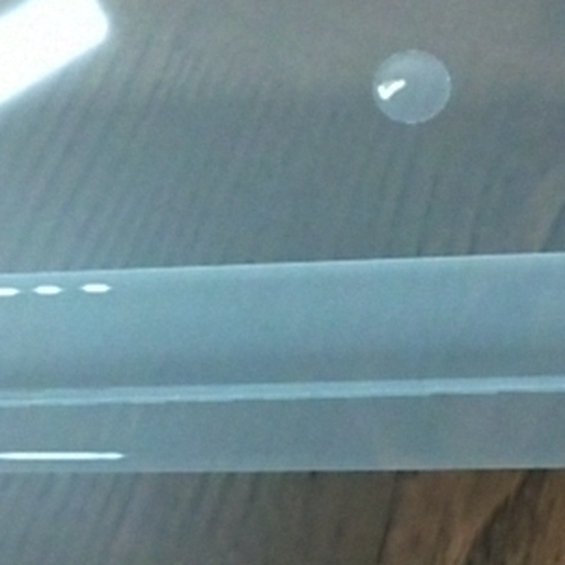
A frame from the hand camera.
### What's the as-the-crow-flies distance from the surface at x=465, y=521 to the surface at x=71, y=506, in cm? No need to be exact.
about 7 cm

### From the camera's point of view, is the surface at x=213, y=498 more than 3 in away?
yes

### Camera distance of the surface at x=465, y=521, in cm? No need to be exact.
about 19 cm

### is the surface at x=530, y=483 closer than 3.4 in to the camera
no

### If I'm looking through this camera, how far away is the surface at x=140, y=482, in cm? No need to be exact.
about 20 cm

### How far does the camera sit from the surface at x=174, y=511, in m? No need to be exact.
about 0.20 m

